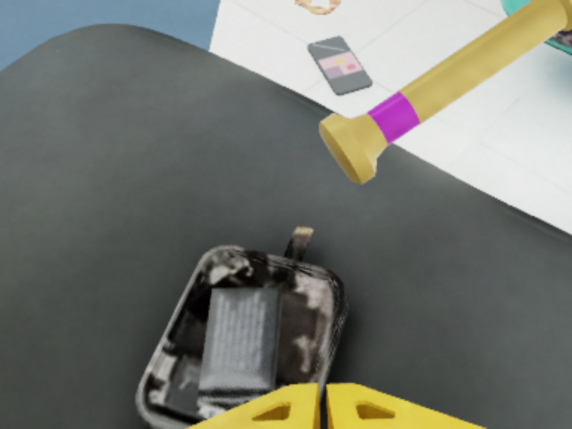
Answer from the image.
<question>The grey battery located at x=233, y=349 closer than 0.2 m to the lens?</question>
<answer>Yes.</answer>
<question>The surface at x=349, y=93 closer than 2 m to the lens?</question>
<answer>Yes.</answer>
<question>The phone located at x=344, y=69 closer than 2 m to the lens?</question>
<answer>Yes.</answer>
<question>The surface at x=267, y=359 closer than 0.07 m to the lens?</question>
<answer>No.</answer>
